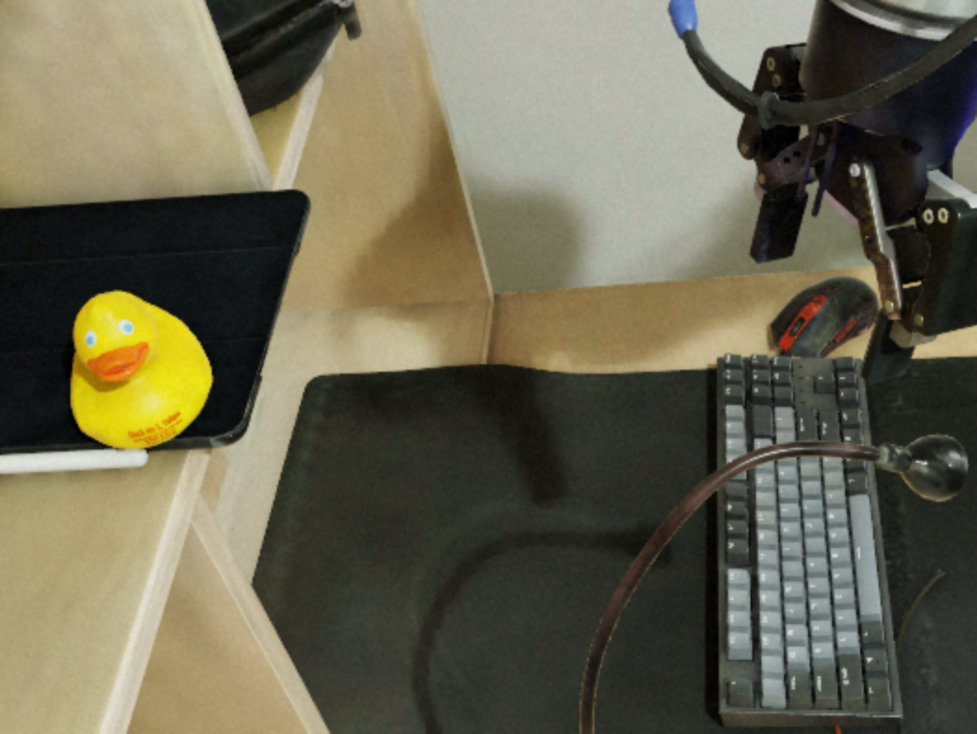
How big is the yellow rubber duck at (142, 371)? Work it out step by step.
Actual span ≈ 6.4 cm
Edges: (72, 367), (211, 376)
Span in pixels = sqrt((211 - 72)^2 + (376 - 367)^2) = 139 px
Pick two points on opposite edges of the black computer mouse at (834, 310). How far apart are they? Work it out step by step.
Actual span ≈ 11.2 cm
Edges: (774, 347), (871, 288)
Span in pixels = sqrt((871 - 774)^2 + (347 - 288)^2) = 114 px
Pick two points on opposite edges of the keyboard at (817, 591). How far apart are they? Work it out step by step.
Actual span ≈ 13.1 cm
Edges: (718, 593), (887, 591)
Span in pixels = sqrt((887 - 718)^2 + (593 - 591)^2) = 169 px
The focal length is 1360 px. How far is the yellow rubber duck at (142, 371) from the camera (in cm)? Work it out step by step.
Distance = focal length * actual span / span in pixels = 1360 * 6.4 / 139 = 62.6 cm
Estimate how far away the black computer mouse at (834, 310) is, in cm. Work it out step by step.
Distance = focal length * actual span / span in pixels = 1360 * 11.2 / 114 = 133.6 cm
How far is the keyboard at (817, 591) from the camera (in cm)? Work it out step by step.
Distance = focal length * actual span / span in pixels = 1360 * 13.1 / 169 = 105.4 cm
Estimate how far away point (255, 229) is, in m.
0.714
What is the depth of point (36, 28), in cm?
67.4
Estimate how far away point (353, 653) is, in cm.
107.9
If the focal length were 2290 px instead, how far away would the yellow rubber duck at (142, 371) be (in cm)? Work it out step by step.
Distance = focal length * actual span / span in pixels = 2290 * 6.4 / 139 = 105.4 cm
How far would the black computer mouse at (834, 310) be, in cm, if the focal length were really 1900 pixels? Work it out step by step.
Distance = focal length * actual span / span in pixels = 1900 * 11.2 / 114 = 186.7 cm
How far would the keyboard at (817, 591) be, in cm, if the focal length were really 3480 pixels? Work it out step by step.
Distance = focal length * actual span / span in pixels = 3480 * 13.1 / 169 = 269.8 cm
